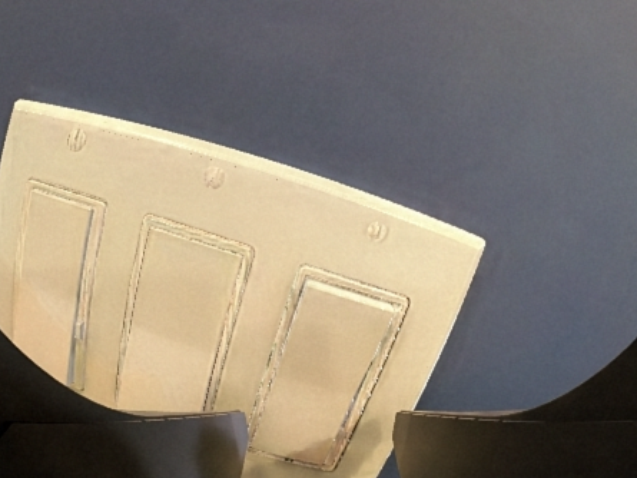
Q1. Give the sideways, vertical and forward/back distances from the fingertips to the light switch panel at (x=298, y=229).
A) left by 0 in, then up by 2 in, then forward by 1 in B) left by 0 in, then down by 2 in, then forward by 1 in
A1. A) left by 0 in, then up by 2 in, then forward by 1 in

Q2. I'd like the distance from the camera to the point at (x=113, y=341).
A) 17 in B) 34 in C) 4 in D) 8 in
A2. C) 4 in

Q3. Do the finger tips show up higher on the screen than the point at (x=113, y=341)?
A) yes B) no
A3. B) no

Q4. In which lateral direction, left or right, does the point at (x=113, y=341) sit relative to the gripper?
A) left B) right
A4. A) left

